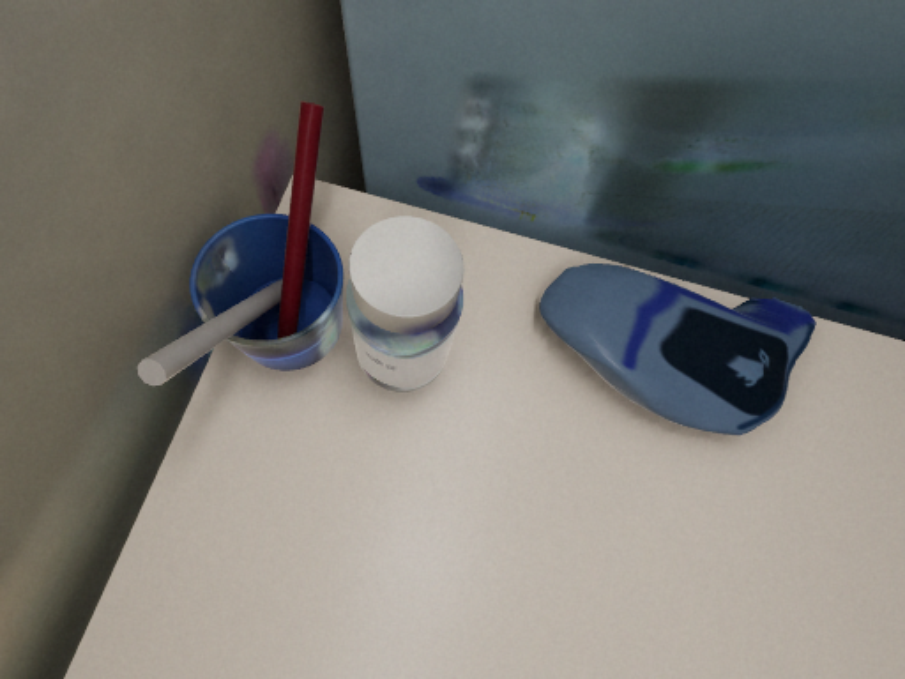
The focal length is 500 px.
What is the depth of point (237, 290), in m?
0.242
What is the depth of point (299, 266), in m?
0.218
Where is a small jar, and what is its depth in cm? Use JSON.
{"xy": [377, 358], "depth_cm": 20.3}
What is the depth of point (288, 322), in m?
0.230
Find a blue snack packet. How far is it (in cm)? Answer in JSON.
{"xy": [663, 343], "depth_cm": 24.1}
